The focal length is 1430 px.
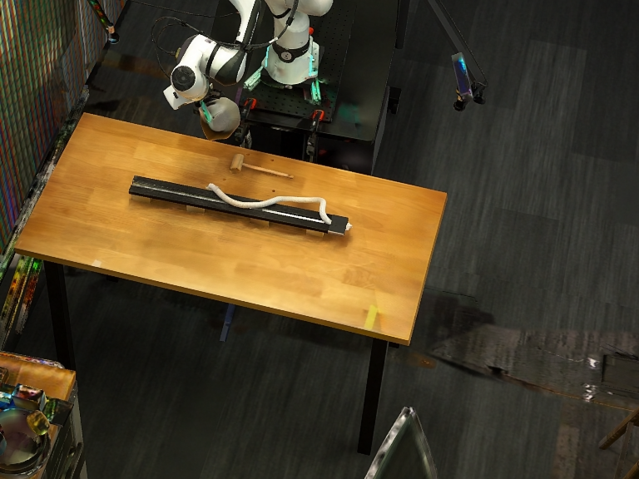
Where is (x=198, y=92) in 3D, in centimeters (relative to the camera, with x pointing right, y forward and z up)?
(-34.3, 405.6, 41.6)

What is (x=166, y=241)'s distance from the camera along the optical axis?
4.295 metres

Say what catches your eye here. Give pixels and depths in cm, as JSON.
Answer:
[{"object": "white rope", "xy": [314, 199], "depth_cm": 438.1}, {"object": "black grooved rail", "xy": [279, 212], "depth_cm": 433.2}, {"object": "wooden mallet", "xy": [235, 170], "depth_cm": 447.2}]

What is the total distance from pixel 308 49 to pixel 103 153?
0.733m

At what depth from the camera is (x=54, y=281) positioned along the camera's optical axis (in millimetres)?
4409

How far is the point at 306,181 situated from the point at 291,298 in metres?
0.469

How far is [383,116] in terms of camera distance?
4.786 metres

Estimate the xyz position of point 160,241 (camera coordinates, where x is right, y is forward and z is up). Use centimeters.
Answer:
(-47.8, 429.4, -0.6)

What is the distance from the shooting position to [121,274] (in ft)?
13.819

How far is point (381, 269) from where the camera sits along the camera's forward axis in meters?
4.272

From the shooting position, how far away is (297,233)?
14.258 ft

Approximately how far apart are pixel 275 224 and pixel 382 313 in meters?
0.456

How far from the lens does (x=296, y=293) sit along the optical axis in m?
4.194

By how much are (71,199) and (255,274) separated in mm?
629

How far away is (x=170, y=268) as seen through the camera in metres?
4.229

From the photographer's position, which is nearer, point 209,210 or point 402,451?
point 402,451

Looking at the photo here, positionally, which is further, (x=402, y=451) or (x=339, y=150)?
(x=339, y=150)

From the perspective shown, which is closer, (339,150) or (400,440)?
(400,440)
